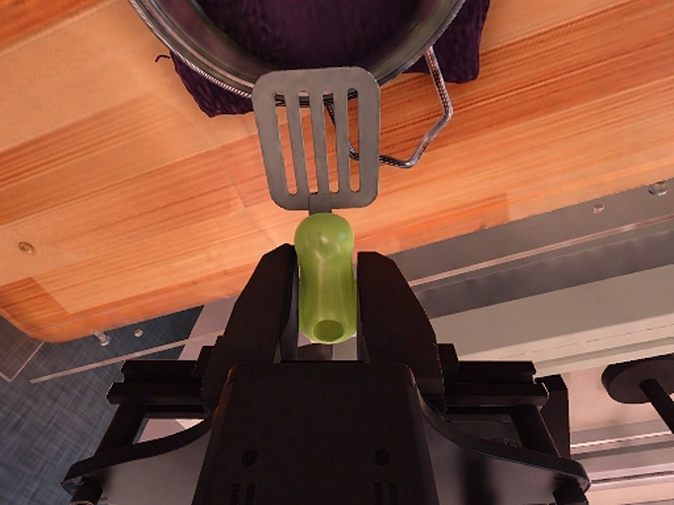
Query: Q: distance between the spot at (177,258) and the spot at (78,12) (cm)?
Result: 10.9 cm
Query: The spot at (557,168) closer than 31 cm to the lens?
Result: yep
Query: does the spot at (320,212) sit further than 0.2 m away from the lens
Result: nope
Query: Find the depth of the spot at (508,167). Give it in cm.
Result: 16.4 cm
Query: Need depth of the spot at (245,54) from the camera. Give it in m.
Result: 0.128 m
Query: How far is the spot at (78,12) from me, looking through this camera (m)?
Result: 0.134 m
